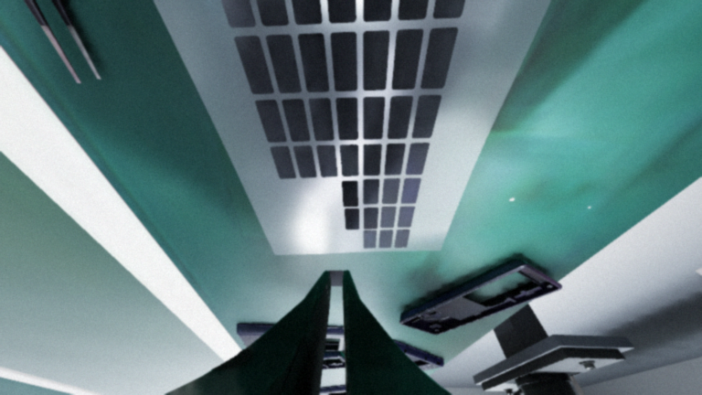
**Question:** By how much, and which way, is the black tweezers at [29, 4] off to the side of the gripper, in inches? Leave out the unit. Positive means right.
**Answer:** -3.2

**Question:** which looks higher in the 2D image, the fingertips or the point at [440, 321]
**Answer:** the fingertips

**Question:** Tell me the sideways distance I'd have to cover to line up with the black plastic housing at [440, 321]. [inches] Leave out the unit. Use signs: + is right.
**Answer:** 4.0

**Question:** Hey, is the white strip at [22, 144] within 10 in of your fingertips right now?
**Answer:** yep

